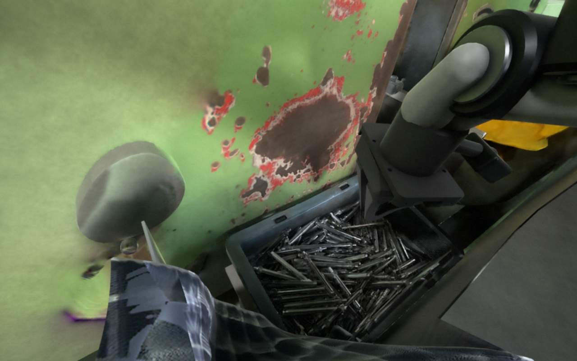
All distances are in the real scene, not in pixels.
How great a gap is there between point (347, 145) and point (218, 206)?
0.213 meters

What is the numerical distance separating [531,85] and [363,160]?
14.6 cm

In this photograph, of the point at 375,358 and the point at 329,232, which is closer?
the point at 375,358

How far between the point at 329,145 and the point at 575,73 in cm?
26.4

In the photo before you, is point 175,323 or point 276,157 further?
point 276,157

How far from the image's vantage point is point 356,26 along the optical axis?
262mm

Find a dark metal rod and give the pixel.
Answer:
[302, 284]

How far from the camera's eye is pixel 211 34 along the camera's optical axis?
192 mm

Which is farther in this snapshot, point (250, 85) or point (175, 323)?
point (250, 85)

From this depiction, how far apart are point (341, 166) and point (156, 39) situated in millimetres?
311

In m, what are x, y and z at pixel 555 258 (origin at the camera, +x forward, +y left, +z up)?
(1.516, -1.613, -0.470)

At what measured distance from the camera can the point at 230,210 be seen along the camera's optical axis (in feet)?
1.072

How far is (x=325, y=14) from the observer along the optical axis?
0.768 ft

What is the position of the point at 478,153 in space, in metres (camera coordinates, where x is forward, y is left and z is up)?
(0.243, -0.185, 0.026)

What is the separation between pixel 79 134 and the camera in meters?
0.183

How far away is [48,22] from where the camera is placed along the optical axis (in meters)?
0.142

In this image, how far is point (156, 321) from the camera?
12.4cm

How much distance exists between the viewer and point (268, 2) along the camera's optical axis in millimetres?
200
